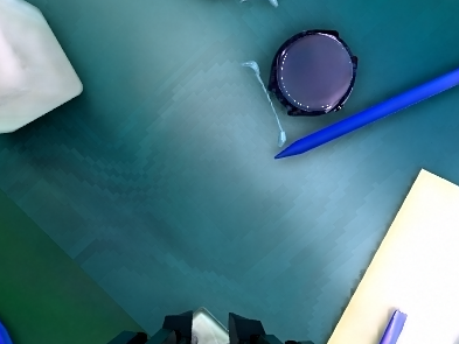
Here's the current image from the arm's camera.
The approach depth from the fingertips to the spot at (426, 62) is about 1.2 centimetres.
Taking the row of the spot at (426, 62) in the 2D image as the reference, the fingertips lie below it.
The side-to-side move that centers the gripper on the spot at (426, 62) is 12.6 centimetres right.
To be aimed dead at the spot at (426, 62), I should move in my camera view up.
